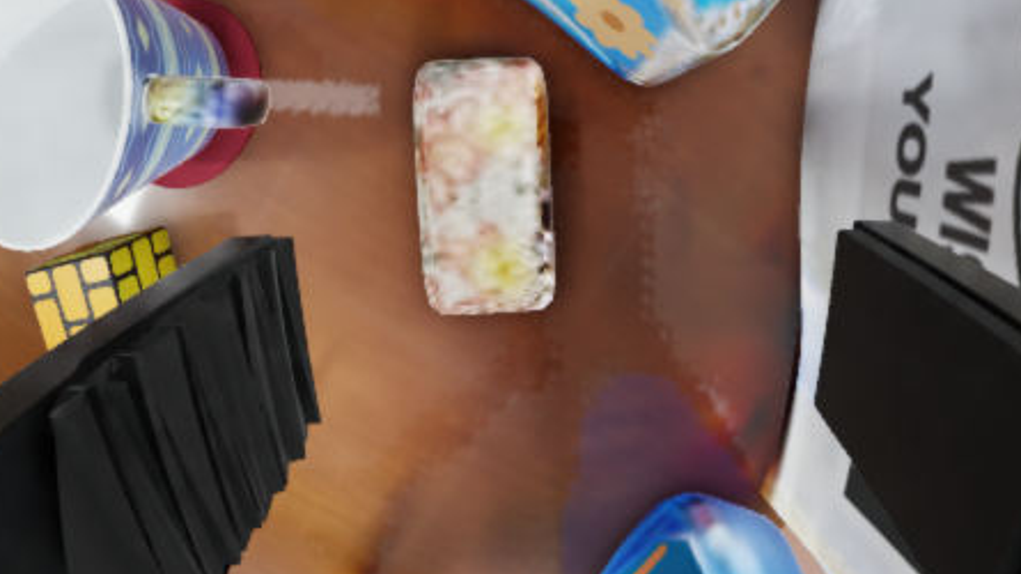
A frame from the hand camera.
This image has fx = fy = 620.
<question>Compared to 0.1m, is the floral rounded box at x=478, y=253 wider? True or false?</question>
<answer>false</answer>
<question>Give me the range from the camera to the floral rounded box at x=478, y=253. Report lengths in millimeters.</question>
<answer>249mm</answer>
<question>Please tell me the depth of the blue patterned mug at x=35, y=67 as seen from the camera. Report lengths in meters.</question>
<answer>0.167m</answer>
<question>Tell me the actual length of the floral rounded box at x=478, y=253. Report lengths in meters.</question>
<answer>0.102m</answer>
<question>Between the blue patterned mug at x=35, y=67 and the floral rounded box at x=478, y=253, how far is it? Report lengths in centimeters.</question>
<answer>20.3cm</answer>
